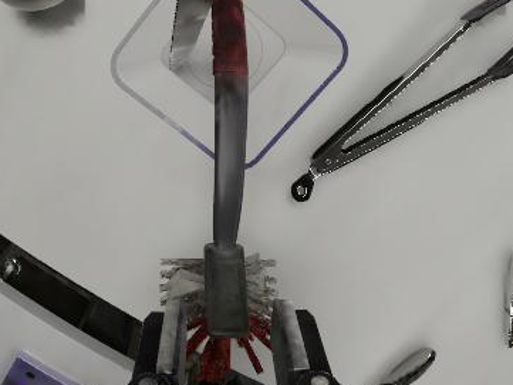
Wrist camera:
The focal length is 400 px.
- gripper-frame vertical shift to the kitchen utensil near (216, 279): down 33mm
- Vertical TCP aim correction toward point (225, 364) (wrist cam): down
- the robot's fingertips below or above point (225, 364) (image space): above
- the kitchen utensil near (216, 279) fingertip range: 83mm
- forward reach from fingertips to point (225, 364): 53mm
